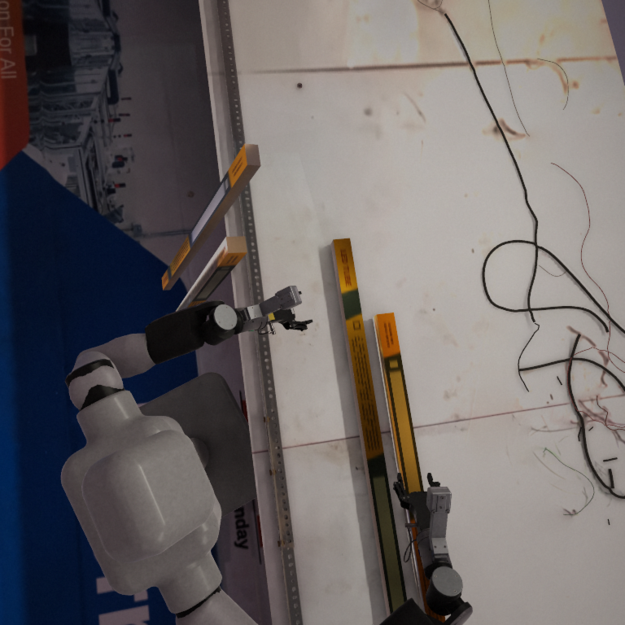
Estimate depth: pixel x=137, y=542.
approx. 2.2 feet

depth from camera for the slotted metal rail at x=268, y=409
approx. 4.6 feet

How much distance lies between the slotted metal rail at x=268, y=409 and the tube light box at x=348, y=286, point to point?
approx. 1.3 feet

